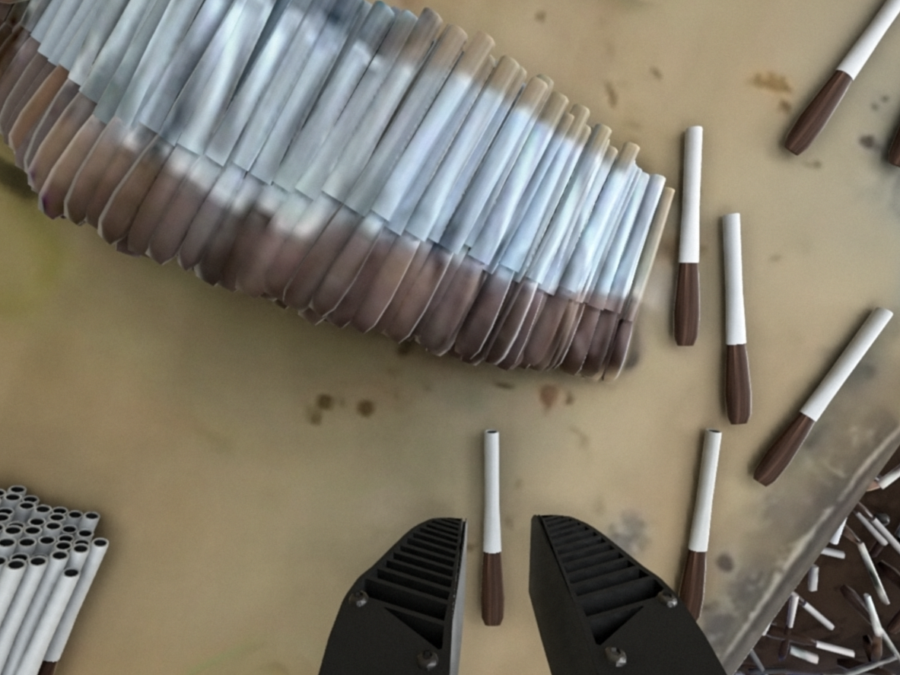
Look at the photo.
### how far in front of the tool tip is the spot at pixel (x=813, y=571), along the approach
approximately 0.142 meters

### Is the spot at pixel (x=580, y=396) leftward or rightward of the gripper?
right

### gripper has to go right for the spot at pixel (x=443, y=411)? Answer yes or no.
no

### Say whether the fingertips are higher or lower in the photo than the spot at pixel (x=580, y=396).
lower

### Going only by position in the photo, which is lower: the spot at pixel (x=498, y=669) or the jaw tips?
the spot at pixel (x=498, y=669)

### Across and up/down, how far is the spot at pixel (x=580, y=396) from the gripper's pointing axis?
right: 0.028 meters, up: 0.041 meters

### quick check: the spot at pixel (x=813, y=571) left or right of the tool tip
right

